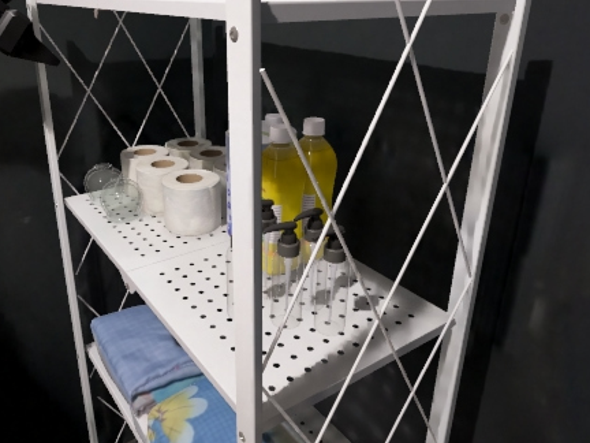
How distant is the clear round container at (123, 200) from the surface at (145, 315), in centimeters?

28.8 cm

How far does the paper roll at (194, 215) sit from the surface at (212, 438), in centimeters?

35.0 cm

What is the distance between the camera and the paper roll at (194, 215), in centimeters?

83.2 cm

What's the z-distance of the clear round container at (123, 200) from the camera, in centimeters?

86.1 cm

